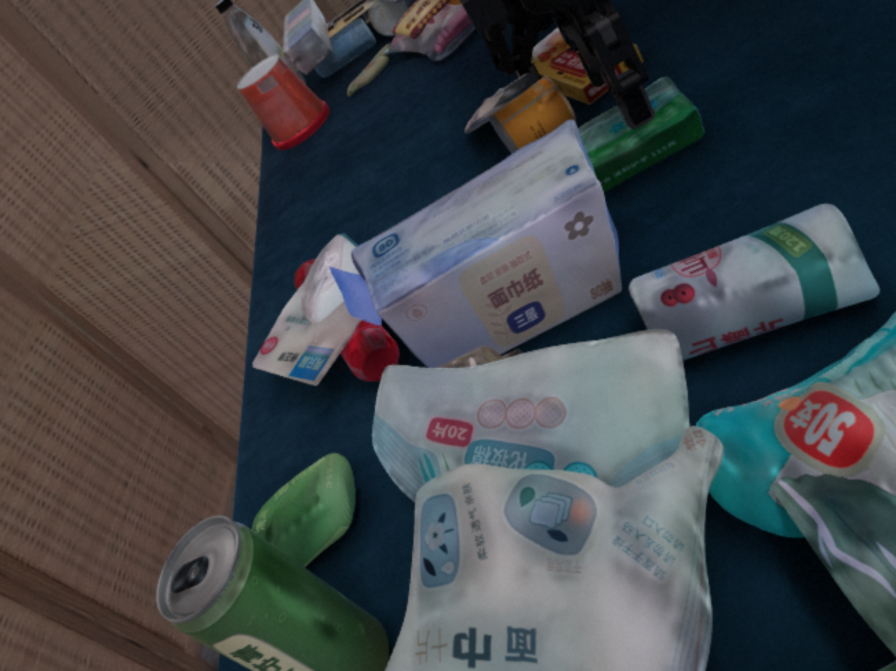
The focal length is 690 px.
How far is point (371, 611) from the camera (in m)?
0.450
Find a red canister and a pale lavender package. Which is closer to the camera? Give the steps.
Red canister: at (280, 90), depth ≈ 109.0 cm
Pale lavender package: at (550, 269), depth ≈ 49.4 cm
Depths: 49.4 < 109.0
Closer to the camera: pale lavender package
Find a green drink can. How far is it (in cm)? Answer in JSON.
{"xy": [272, 593], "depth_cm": 35.3}
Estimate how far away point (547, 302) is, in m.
0.514
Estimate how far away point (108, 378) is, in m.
1.524
